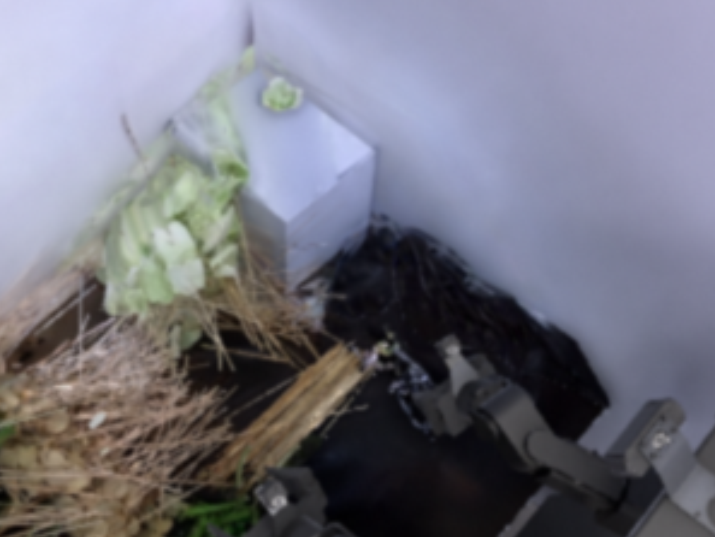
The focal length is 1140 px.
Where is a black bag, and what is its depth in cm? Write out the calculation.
Location: (359, 266)
Endpoints: (354, 317), (385, 224)
Span in the image = sqrt((385 - 354)^2 + (317 - 224)^2) = 98 px
Actual span: about 16.2 cm
Distance = focal length * actual span / span in the image = 1140 * 16.2 / 98 = 188.4 cm
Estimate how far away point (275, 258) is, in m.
1.769
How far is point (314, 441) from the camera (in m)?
1.687
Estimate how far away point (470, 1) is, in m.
1.371
